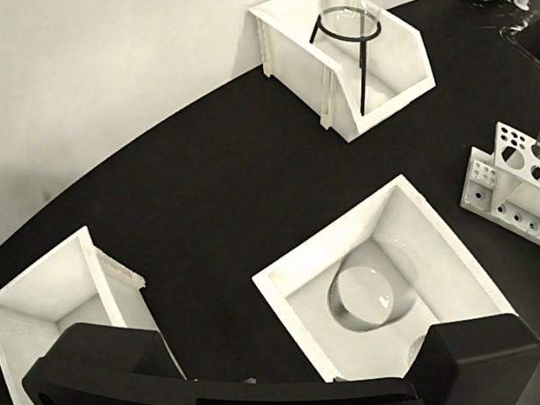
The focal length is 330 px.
- what is distance of the white test tube rack seen at (536,198) to the camera
(Unit: inches)
- Approx. 12 inches
- How far does the camera sit from the tall beaker seen at (382,282)? (Unit: inches)
- Approx. 13 inches
- Less than 6.2 inches between the lens and the clear glass flask seen at (339,7)? Reply YES or NO.
- NO
- Relative to the camera, is the surface at (345,46) nearer than the surface at (203,314)? Reply YES or NO.
- NO
